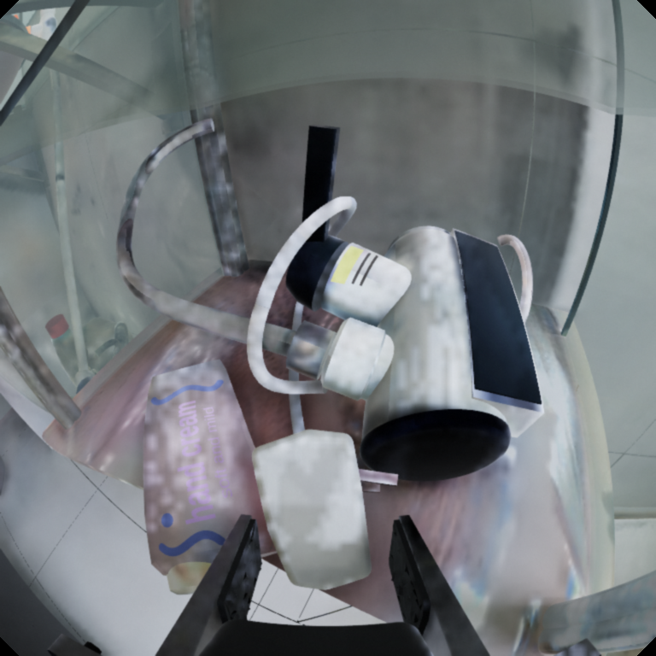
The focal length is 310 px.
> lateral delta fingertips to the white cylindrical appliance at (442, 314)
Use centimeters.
5.0 centimeters to the right.
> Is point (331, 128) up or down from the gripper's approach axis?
For pointing at point (331, 128), the required vertical shift in the end effector's frame is up.
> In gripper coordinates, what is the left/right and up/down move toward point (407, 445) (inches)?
It's 1.2 inches to the right and 1.5 inches up in the gripper's frame.
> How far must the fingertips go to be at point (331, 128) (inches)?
Something like 6.6 inches.
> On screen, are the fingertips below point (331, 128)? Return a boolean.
True.
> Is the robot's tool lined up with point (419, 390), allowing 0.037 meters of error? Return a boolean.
false
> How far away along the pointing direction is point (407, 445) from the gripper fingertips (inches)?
Around 0.4 inches to go.
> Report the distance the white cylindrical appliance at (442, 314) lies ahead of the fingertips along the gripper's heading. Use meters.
Roughly 0.029 meters ahead of the tips.
